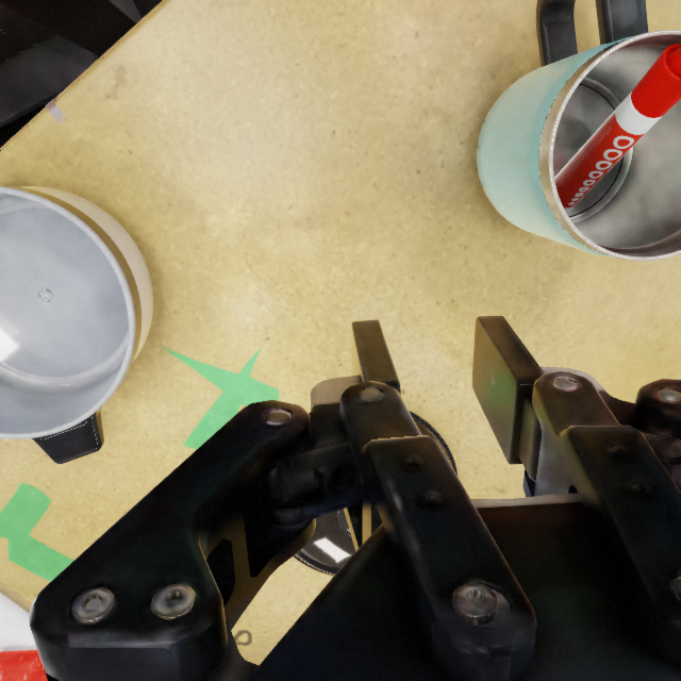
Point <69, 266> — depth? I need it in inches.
About 14.5 inches
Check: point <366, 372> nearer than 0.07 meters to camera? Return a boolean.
False
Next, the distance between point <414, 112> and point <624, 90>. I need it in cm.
About 10.7 centimeters
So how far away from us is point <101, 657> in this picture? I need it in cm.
About 7.8 centimeters
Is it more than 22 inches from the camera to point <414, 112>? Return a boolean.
False
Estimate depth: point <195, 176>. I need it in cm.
About 36.1 centimeters
